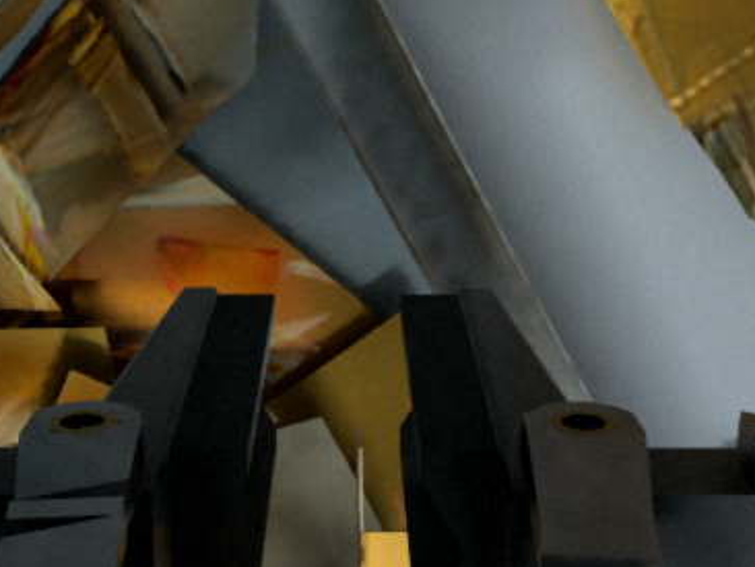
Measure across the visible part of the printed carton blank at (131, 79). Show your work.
True size ~ 4.0 cm
Endpoints: (53, 21), (195, 127)
Apparent size = sqrt((195 - 53)**2 + (127 - 21)**2) = 177 px
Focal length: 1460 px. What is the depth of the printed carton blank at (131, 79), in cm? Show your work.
Depth = focal length * true size / apparent size = 1460 * 4.0 / 177 = 33.0 cm
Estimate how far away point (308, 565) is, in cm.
34.9
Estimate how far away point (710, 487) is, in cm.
12.7
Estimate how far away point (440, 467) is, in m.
0.139
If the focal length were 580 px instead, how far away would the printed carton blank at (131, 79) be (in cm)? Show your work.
Depth = focal length * true size / apparent size = 580 * 4.0 / 177 = 13.1 cm
